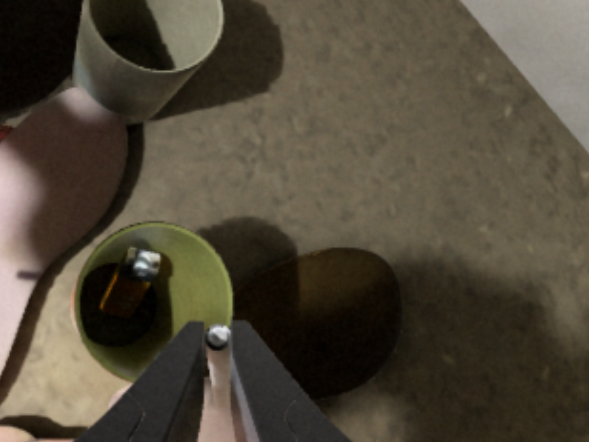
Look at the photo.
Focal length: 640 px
> what depth is the pink insoles at pixel column 18, row 241 at
[metres] No need to be exact. Format: JSON
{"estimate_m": 0.36}
> How far into the scene is pixel column 153, row 79, counting from the camera in metres? No need to be exact. Format: JSON
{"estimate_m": 0.32}
> What depth does the camera see pixel column 366, row 16 at in metres? No need to be exact. Format: JSON
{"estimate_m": 0.51}
> I want the one farther from the camera, pixel column 492, row 69 or pixel column 113, row 119. Format: JSON
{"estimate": "pixel column 492, row 69"}
> Next: pixel column 119, row 166 or pixel column 271, row 48, which is closer to the camera? Format: JSON
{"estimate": "pixel column 119, row 166"}
> Report the depth value at pixel column 6, row 124. [metres] No need to be exact. Format: JSON
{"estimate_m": 0.37}
